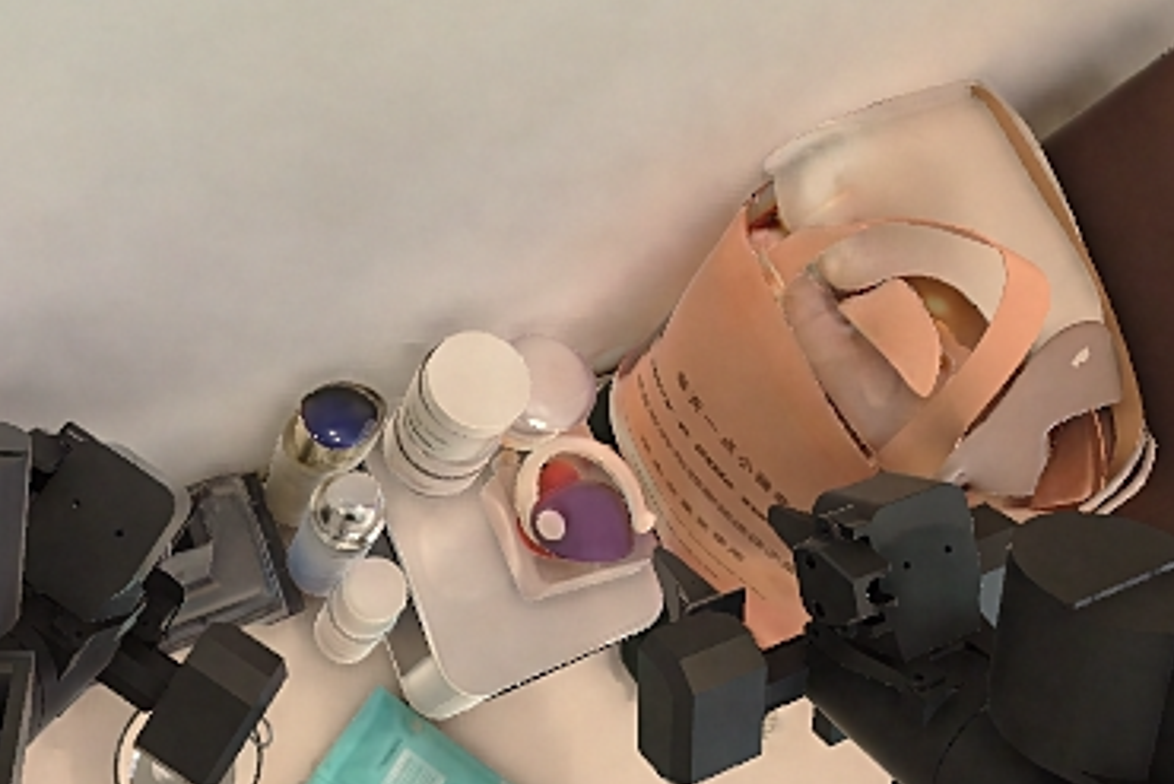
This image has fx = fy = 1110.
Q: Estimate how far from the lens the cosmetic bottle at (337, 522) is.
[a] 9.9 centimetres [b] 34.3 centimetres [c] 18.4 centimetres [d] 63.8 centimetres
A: d
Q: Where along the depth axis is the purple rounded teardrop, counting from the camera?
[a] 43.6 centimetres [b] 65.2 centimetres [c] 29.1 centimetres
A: b
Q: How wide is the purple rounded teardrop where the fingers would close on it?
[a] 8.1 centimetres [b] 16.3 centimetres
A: a
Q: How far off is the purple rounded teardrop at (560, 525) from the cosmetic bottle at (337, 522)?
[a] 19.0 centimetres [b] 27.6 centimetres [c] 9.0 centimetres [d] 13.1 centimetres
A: d
